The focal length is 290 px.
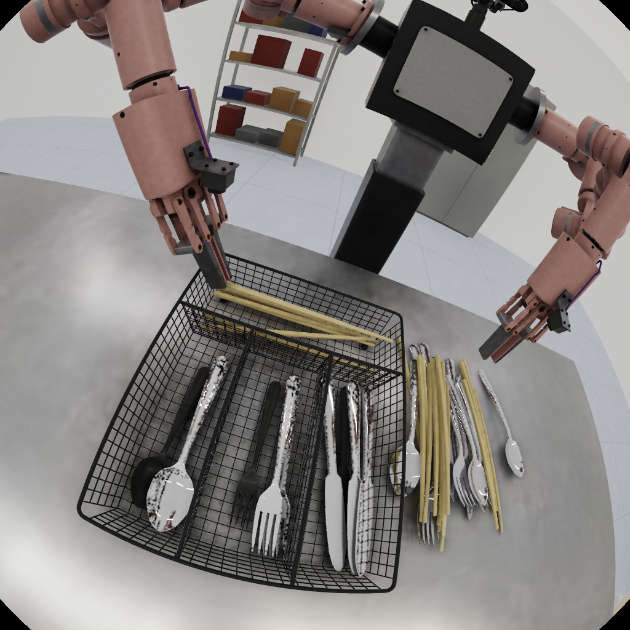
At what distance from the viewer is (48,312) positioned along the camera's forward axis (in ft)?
0.865

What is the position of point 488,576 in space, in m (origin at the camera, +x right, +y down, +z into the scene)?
(0.213, 0.322, 0.210)

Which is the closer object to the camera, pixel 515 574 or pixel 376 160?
pixel 515 574

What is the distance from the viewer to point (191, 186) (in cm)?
22.8

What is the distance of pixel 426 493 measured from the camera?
25.7cm

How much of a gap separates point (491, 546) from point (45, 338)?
60.7 centimetres

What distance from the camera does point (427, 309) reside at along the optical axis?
0.492 m

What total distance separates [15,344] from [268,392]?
32.6 cm

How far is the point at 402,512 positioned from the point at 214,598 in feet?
0.608

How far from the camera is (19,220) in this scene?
0.325 m

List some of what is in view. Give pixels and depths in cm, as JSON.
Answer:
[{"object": "black spoon", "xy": [141, 486], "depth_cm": 19.5}, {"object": "black wire cutlery basket", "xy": [316, 451], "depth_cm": 23.0}, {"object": "tan chopstick", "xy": [357, 328], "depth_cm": 32.8}, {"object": "silver fork", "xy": [284, 512], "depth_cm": 22.4}, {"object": "silver knife", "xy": [354, 429], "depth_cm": 29.1}, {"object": "black fork", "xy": [245, 483], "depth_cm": 23.1}]

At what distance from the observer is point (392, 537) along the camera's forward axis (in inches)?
9.24

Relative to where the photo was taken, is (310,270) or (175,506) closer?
(175,506)

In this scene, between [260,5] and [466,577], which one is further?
[260,5]

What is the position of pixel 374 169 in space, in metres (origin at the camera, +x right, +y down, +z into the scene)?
(0.142, -0.347, 0.630)

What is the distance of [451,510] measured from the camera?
0.267 metres

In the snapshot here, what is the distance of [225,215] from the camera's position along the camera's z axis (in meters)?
0.287

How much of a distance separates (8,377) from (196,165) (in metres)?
0.316
